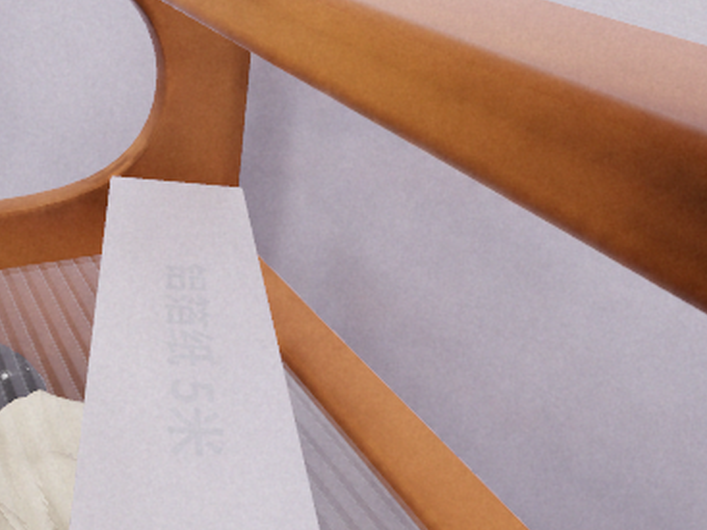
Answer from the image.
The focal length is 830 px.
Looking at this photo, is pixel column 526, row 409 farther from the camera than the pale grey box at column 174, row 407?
Yes.
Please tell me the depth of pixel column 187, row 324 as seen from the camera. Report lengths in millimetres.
188 mm.
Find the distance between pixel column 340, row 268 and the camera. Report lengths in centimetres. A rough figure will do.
36 cm.
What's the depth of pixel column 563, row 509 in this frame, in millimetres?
348 mm.
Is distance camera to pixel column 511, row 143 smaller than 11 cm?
Yes.
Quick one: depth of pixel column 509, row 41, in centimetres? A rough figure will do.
5 cm.
